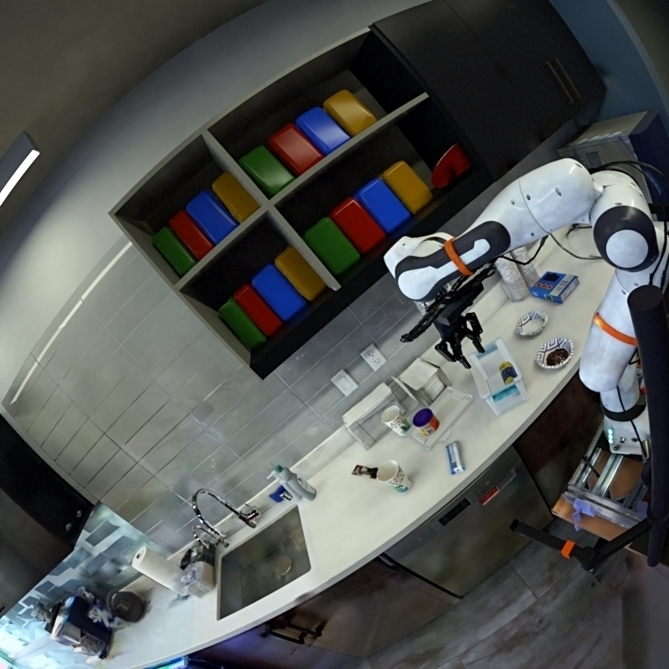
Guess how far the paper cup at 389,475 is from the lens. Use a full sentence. The paper cup at 389,475 appears at a camera distance of 1144 mm.
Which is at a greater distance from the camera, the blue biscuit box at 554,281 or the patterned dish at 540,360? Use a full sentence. Between the blue biscuit box at 554,281 and the patterned dish at 540,360, the object deeper in the scene is the blue biscuit box.
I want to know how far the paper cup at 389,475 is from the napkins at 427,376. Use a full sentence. The distance separating the paper cup at 389,475 and the napkins at 427,376 is roughly 438 mm.
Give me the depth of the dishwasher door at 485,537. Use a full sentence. The dishwasher door at 485,537 appears at a camera distance of 1099 mm.
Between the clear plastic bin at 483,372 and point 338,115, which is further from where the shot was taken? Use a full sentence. Comparing how far point 338,115 and the clear plastic bin at 483,372 are from the camera, the farther is the clear plastic bin at 483,372.
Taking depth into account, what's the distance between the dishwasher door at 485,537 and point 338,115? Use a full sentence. The distance of the dishwasher door at 485,537 from point 338,115 is about 1662 mm.
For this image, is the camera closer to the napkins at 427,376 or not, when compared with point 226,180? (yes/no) no
